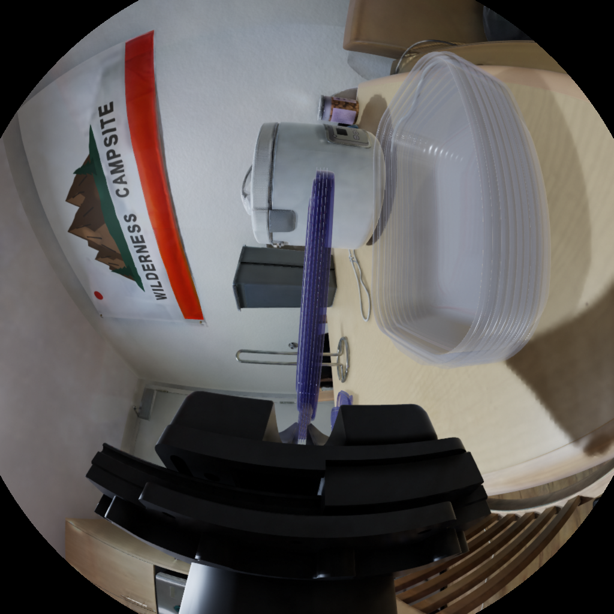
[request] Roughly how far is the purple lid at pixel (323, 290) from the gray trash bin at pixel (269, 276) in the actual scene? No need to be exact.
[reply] The actual distance between the purple lid at pixel (323, 290) and the gray trash bin at pixel (269, 276) is close to 28 inches.
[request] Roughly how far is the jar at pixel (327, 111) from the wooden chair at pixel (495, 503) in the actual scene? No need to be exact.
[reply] The actual distance between the jar at pixel (327, 111) and the wooden chair at pixel (495, 503) is close to 41 inches.
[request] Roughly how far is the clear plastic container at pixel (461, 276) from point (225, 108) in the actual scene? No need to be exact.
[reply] The actual distance between the clear plastic container at pixel (461, 276) and point (225, 108) is close to 33 inches.
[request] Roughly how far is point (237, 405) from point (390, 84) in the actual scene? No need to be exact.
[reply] The actual distance between point (237, 405) and point (390, 84) is close to 22 inches.
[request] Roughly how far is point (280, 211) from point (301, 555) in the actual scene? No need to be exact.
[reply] The actual distance between point (280, 211) and point (301, 555) is close to 16 inches.
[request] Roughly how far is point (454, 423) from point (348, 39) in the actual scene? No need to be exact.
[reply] The actual distance between point (454, 423) and point (348, 39) is close to 31 inches.
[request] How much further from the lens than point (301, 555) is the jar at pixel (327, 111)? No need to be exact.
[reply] Relative to the camera, the jar at pixel (327, 111) is deeper than point (301, 555) by 20 inches.
